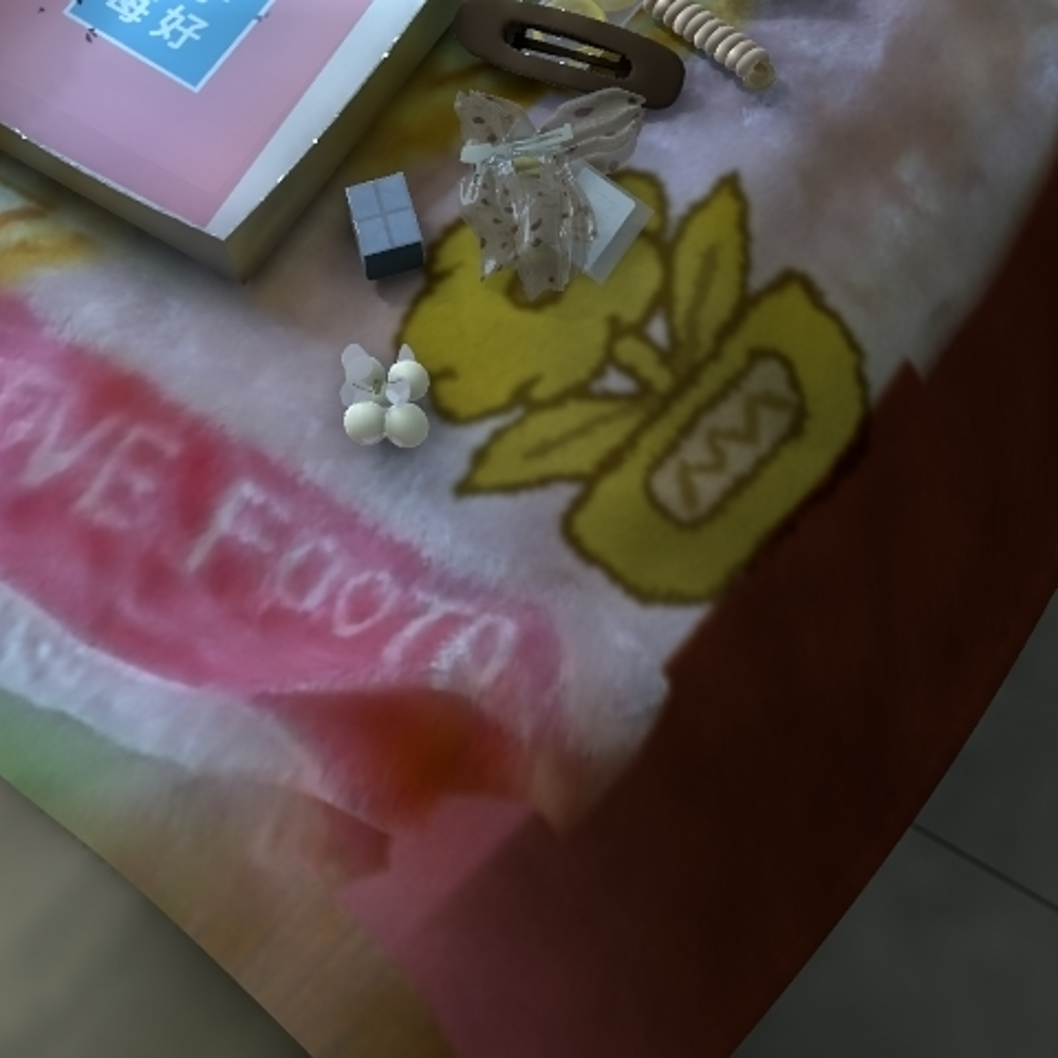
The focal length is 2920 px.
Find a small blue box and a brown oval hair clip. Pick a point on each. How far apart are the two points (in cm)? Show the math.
Small blue box: pixel (375, 225), depth: about 134.6 cm
Brown oval hair clip: pixel (494, 27), depth: about 139.6 cm
Offset in the image plane: about 11.5 cm
Depth offset = 139.6 - 134.6 = 5.0 cm
Total distance = sqrt(offset in the image plane^2 + depth offset^2) = sqrt(11.5^2 + 5.0^2) = 12.5 cm
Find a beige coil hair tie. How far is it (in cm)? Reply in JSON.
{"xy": [682, 18], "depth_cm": 139.9}
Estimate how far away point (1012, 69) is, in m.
1.431
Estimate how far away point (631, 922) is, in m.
1.363
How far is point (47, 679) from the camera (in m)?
1.273
